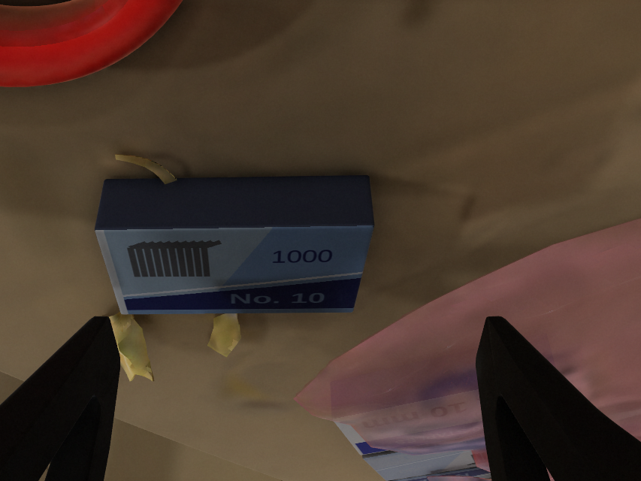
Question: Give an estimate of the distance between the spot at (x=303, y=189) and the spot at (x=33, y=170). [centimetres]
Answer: 5.3 centimetres.

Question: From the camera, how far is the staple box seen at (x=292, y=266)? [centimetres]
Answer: 13.7 centimetres.

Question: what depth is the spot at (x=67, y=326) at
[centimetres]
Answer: 18.4 centimetres.

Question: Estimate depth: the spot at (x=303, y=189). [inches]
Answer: 5.2 inches.

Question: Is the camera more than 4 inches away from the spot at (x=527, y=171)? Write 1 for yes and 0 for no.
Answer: 1

